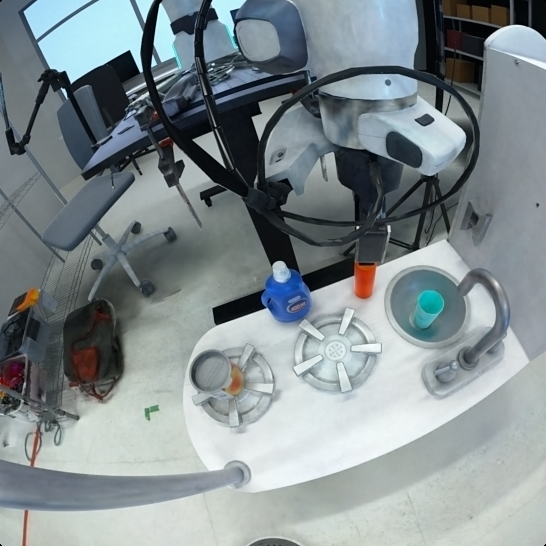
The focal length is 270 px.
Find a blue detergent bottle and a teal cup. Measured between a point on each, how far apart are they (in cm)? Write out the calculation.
Blue detergent bottle: pixel (289, 306), depth ≈ 40.6 cm
Teal cup: pixel (430, 311), depth ≈ 44.0 cm
Difference in the image plane ≈ 27.4 cm
Depth difference = 44.0 − 40.6 = 3.4 cm
Total distance = √(difference in the image plane² + depth difference²) = √(27.4² + 3.4²) = 27.6 cm
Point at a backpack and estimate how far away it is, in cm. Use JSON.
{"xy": [86, 340], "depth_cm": 96.1}
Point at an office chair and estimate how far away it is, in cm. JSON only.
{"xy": [69, 222], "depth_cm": 91.3}
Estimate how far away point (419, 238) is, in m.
0.91
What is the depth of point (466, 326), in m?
0.35
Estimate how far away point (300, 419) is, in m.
0.35
